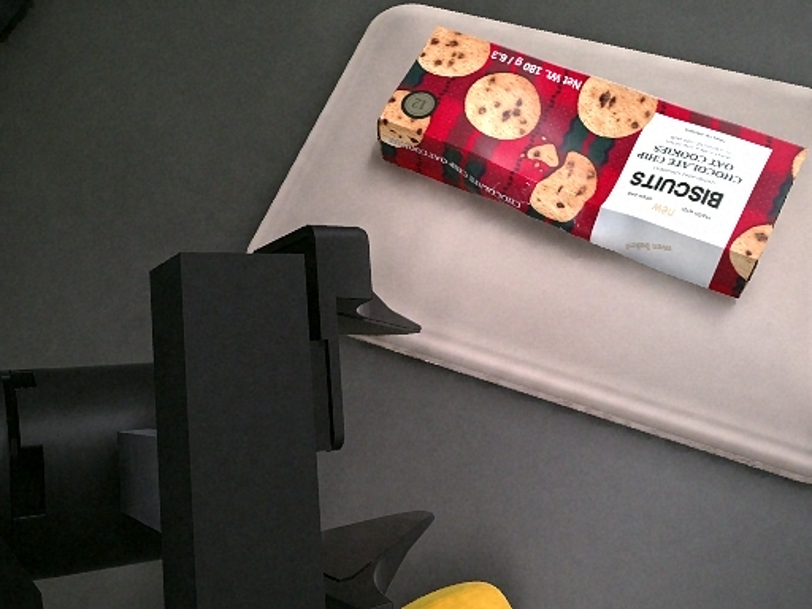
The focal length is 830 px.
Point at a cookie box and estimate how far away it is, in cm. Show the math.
Pixel: (470, 116)
Edge pixels: (393, 92), (773, 224)
Span in the image = √((773 − 393)² + (224 − 92)²) = 402 px
Real span ≈ 23.1 cm
Distance from the camera = focal length × real span / span in the image = 830 × 23.1 / 402 = 47.7 cm
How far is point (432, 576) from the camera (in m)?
0.434
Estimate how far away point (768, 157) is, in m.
0.466
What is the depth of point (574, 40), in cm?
57.8
